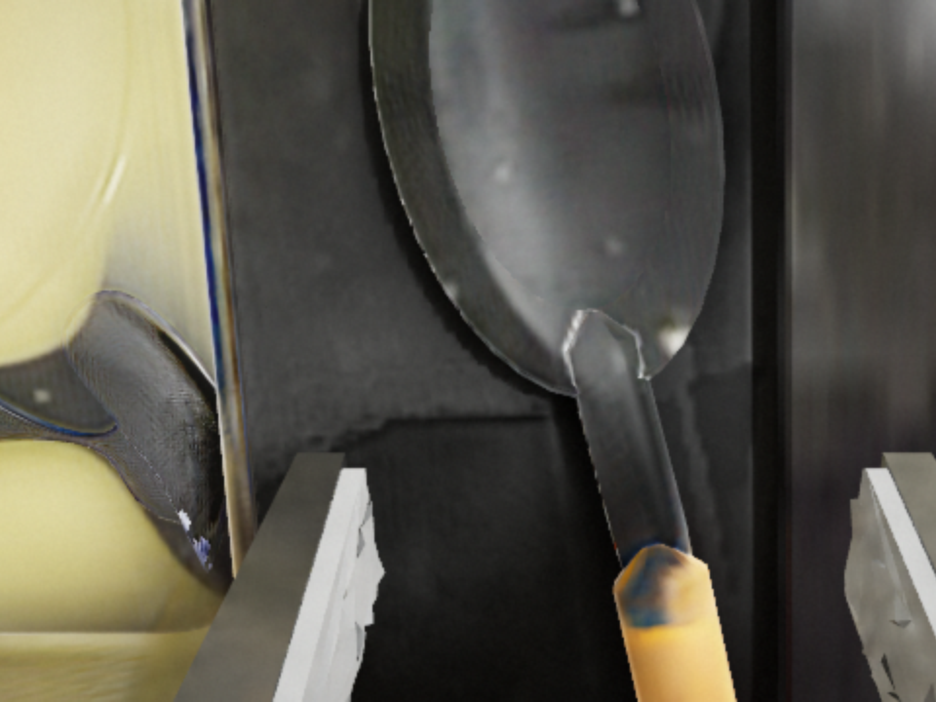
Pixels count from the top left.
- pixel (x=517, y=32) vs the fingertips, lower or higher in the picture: higher
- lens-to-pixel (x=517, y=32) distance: 17.4cm
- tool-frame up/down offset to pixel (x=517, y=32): up: 2.5cm
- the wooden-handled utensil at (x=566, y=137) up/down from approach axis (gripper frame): up: 1.0cm
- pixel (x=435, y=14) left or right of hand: left
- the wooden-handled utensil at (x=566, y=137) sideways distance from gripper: left: 0.4cm
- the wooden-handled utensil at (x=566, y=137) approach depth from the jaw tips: 8.6cm
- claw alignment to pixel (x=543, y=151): left: 0.8cm / up: 0.8cm
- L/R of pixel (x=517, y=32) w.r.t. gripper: left
